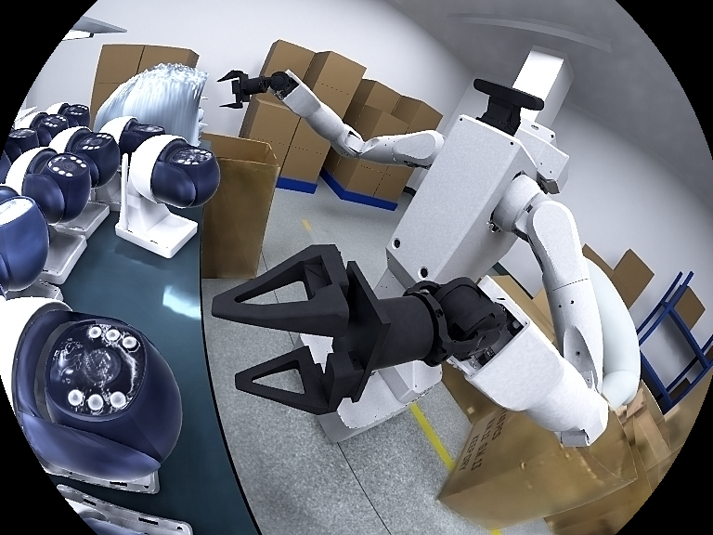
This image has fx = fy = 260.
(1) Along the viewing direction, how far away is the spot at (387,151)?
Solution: 826 mm or so.
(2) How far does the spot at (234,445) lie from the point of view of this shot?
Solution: 747 mm.
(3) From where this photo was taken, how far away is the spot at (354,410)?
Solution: It's roughly 868 mm from the lens.
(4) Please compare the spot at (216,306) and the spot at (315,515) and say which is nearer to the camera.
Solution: The spot at (216,306) is closest.
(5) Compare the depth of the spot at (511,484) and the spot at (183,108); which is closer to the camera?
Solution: Should be the spot at (183,108).
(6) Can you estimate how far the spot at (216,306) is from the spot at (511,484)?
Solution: Roughly 1099 mm in a straight line.
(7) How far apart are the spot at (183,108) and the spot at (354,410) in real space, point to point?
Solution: Around 1080 mm.
